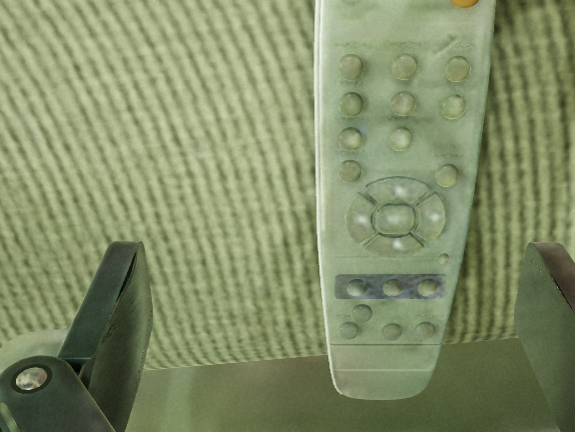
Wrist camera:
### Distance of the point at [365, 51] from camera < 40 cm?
Yes.

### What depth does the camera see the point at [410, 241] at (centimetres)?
In camera coordinates, the point at [410, 241] has a depth of 21.0 cm.

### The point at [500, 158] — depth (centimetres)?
The point at [500, 158] lies at roughly 22.3 cm from the camera.

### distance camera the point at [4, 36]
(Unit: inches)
Measured from the camera, the point at [4, 36] is 8.3 in away.

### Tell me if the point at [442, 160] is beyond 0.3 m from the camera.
No.

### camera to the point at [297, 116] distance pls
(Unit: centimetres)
The point at [297, 116] appears at a camera distance of 22.0 cm.

